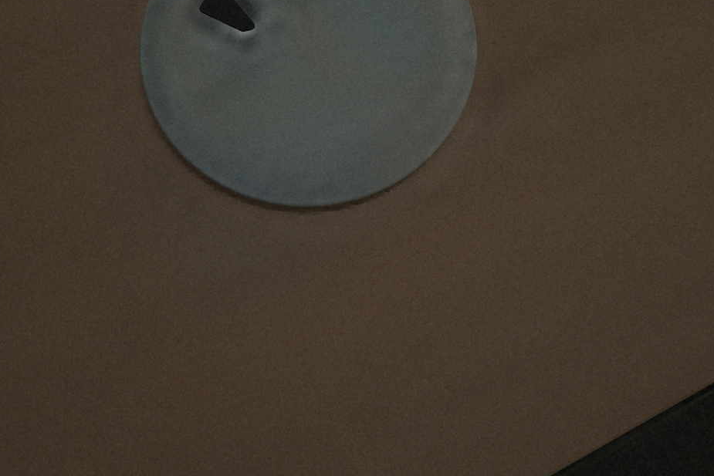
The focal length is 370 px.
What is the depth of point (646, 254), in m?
0.078
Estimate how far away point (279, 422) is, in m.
0.074
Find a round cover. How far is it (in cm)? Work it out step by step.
Position in the image: (303, 47)
Edge pixels: (138, 51), (476, 51)
Size in pixels = 476 - 138 = 338 px
Physical size ~ 7.5 cm
Distance from the camera = focal length * physical size / size in pixels = 370 * 7.5 / 338 = 8.2 cm
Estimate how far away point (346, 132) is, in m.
0.080
